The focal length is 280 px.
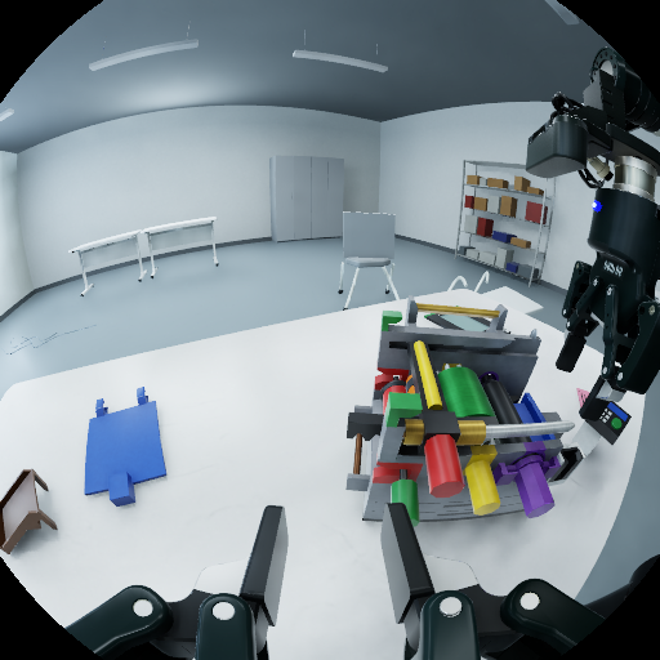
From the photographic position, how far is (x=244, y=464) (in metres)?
0.247

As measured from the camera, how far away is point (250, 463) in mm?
249

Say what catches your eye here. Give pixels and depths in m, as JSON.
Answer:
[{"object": "cover", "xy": [125, 437], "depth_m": 0.244}, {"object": "yellow cylinder", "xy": [480, 487], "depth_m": 0.126}]

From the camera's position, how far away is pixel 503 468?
0.138 meters

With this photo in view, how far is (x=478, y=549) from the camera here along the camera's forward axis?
0.156m

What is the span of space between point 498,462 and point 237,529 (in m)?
0.210

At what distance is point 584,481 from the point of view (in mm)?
184

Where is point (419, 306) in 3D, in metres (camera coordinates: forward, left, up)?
(0.231, -0.078, 0.021)

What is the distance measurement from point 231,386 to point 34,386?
0.428m

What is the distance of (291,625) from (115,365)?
0.466 meters

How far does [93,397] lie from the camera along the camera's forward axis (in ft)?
0.994

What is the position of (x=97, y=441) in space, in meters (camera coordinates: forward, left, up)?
(0.228, 0.279, -0.134)

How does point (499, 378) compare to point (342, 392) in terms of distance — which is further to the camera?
point (342, 392)

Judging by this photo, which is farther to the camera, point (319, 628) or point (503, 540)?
point (503, 540)

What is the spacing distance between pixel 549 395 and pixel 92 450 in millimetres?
630

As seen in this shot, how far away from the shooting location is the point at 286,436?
28.5 centimetres

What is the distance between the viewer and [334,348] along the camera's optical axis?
0.450 metres

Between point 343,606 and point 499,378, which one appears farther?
point 499,378
